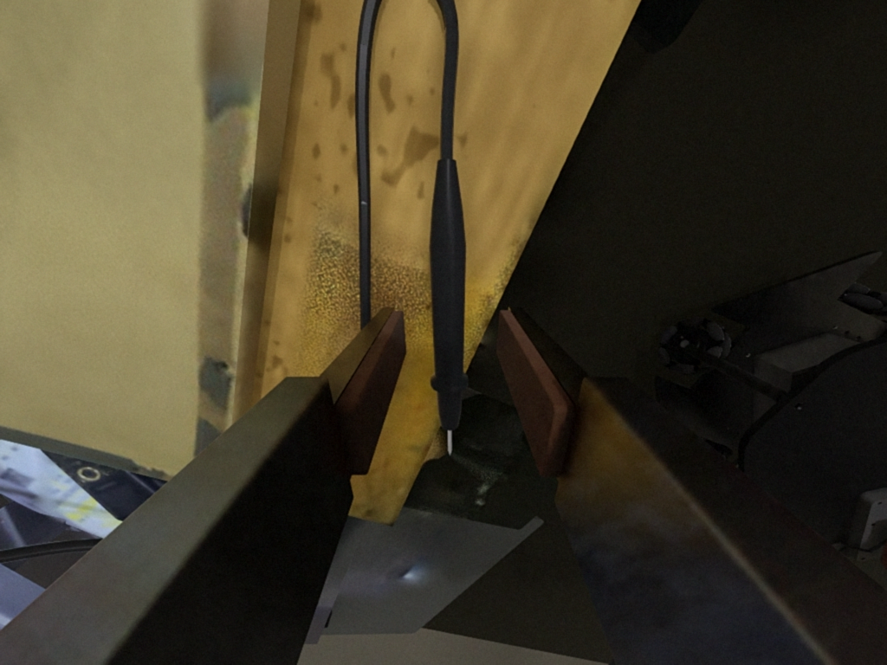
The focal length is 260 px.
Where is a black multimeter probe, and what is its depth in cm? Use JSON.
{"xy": [449, 383], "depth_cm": 9.2}
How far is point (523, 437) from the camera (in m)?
0.258
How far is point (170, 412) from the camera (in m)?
0.095
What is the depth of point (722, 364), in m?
0.475
